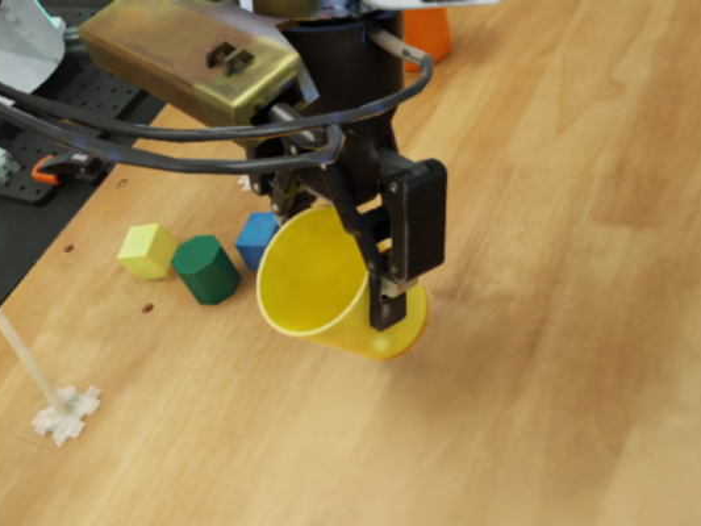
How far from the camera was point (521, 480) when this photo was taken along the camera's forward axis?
0.50 meters

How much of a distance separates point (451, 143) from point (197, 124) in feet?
0.88

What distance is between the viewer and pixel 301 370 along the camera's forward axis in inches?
23.79

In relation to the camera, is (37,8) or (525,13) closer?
(525,13)

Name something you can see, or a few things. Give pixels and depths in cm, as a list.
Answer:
- taped upright stick (61, 408): 64.5 cm
- yellow block (146, 247): 70.3 cm
- green octagonal block (220, 278): 66.2 cm

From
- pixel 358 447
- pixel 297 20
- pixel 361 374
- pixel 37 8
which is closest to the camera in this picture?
pixel 297 20

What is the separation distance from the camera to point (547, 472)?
0.49 metres

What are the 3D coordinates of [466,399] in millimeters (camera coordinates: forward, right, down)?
(544, 70, 82)

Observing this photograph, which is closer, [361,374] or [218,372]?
[361,374]

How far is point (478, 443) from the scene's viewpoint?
0.52 meters

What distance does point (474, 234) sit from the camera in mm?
633

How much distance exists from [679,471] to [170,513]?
0.989 ft

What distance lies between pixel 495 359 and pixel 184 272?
0.24 metres

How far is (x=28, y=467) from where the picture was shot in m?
0.63

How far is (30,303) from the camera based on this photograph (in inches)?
29.77

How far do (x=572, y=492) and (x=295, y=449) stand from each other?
0.17 m

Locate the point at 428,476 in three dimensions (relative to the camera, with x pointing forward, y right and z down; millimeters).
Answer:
(518, 44, 122)

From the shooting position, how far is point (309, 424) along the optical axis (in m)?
0.57
